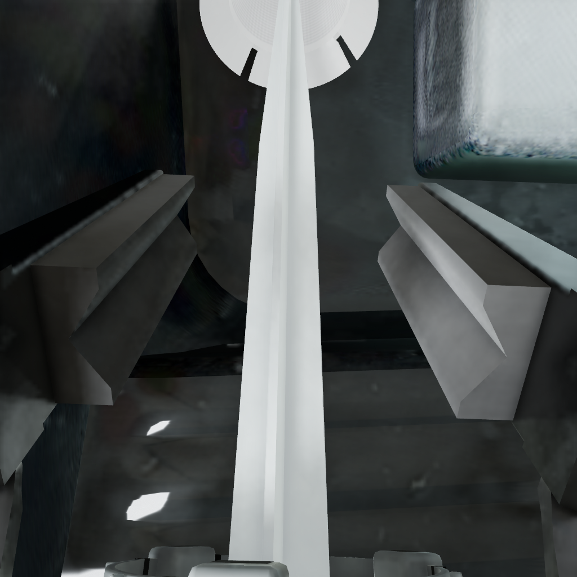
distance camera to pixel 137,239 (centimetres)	6.9
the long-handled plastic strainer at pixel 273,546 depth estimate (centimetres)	11.2
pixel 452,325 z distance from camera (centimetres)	7.2
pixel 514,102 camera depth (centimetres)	18.4
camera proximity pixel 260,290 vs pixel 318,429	pixel 318,429
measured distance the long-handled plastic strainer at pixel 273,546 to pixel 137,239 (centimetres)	8.3
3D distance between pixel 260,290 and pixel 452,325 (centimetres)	9.2
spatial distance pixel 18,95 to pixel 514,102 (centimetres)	17.5
